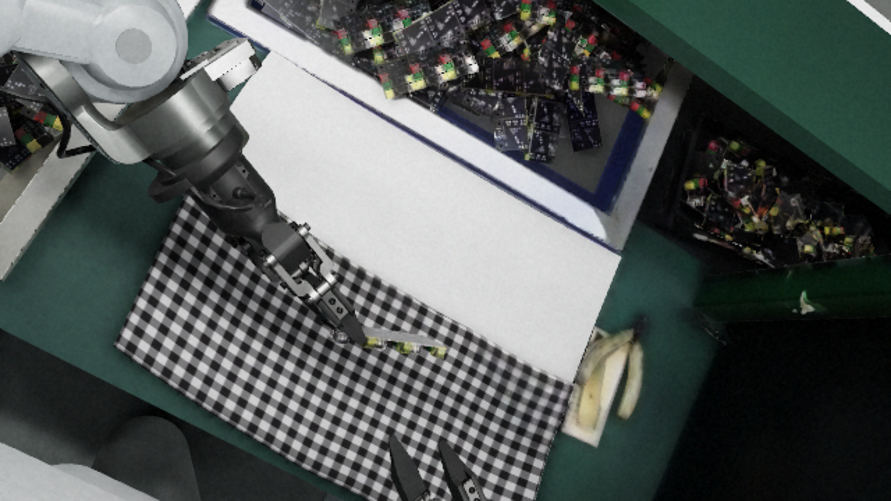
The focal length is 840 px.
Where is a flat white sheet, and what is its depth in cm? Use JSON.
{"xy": [287, 120], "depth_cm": 88.1}
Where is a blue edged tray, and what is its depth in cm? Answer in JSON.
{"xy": [604, 206], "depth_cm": 100.0}
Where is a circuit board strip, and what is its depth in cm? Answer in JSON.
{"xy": [397, 337], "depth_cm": 71.4}
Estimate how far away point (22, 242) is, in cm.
78.3
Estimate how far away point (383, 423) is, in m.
0.875
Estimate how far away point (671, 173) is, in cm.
104.1
